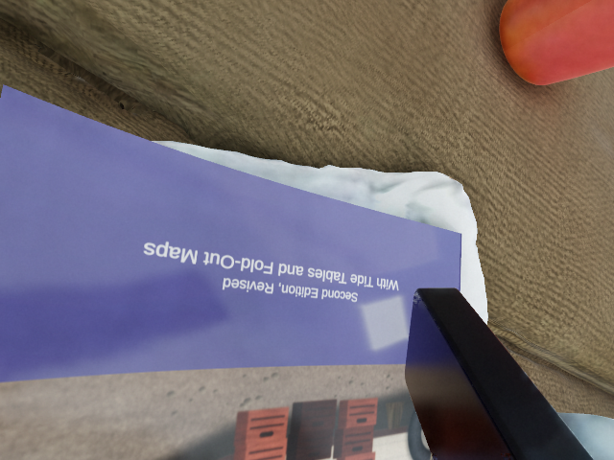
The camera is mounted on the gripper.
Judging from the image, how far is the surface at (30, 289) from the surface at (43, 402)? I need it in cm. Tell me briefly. The surface at (30, 289) and the surface at (43, 402) are 2.2 cm apart.
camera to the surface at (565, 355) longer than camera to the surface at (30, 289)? Yep.
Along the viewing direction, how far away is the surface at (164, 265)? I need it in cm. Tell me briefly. The surface at (164, 265) lies at roughly 8.9 cm from the camera.
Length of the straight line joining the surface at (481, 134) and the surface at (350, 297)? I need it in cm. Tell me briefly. The surface at (350, 297) lies at a distance from the surface at (481, 134) of about 12.2 cm.
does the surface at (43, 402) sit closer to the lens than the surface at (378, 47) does Yep.
